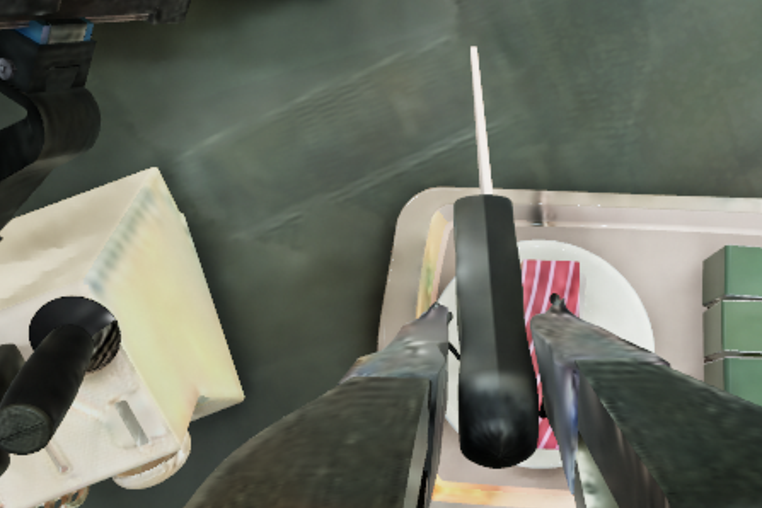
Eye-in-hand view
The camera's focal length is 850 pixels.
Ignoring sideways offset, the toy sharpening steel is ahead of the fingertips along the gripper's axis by 8.3 cm.
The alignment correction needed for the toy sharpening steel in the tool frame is 11.3 cm to the left and 5.6 cm down.
